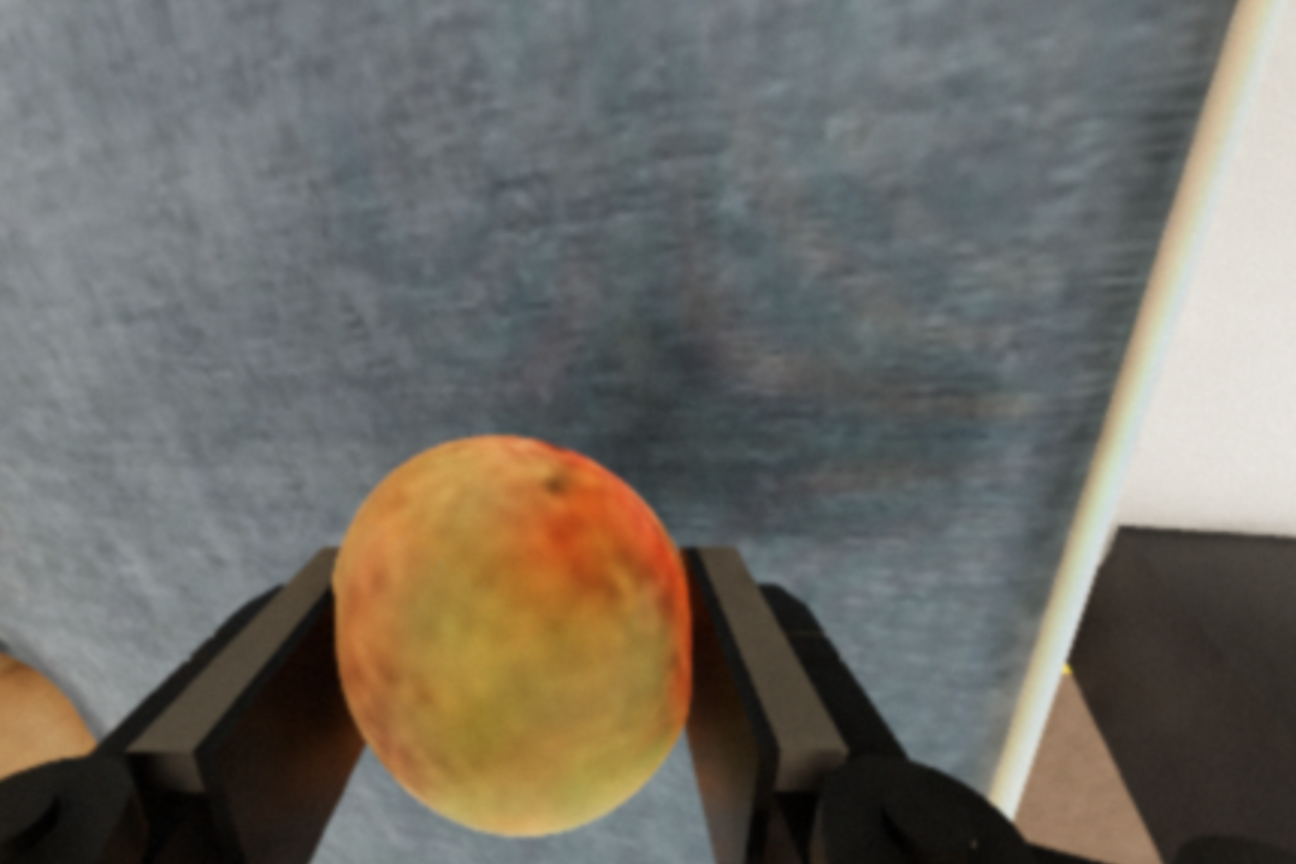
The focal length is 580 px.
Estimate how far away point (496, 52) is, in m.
0.09
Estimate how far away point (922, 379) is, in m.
0.10
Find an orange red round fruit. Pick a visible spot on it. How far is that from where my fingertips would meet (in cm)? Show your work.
Where the fingertips would meet: at (530, 630), depth ≈ 7.6 cm
Orange red round fruit: at (515, 644), depth ≈ 5.5 cm
Ahead = object depth - fingertip depth = 5.5 - 7.6 = -2.1 cm
Right of the fingertips ≈ 0.1 cm
Down from the fingertips ≈ -0.4 cm
Distance = sqrt(ahead^2 + right^2 + down^2) = sqrt((-2.1)^2 + 0.1^2 + (-0.4)^2) = 2.1 cm
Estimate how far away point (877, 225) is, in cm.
8.8
